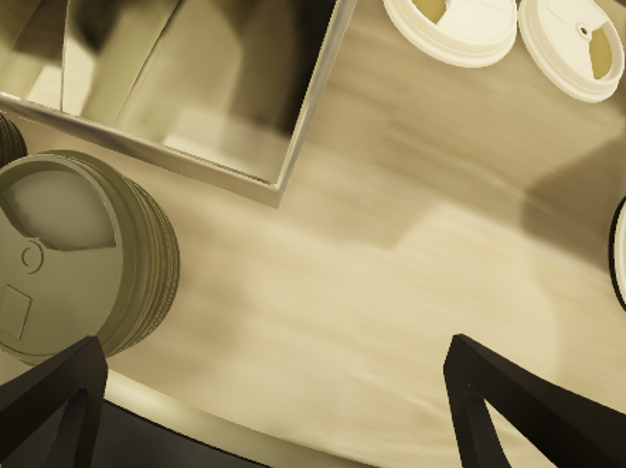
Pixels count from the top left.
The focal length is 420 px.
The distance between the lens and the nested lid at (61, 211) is 144 mm.
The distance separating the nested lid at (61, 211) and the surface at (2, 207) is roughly 26 mm.
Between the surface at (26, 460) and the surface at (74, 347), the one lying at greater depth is the surface at (26, 460).
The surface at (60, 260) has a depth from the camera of 133 mm.
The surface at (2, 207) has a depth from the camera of 133 mm.
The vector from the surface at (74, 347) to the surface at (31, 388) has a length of 24 mm.
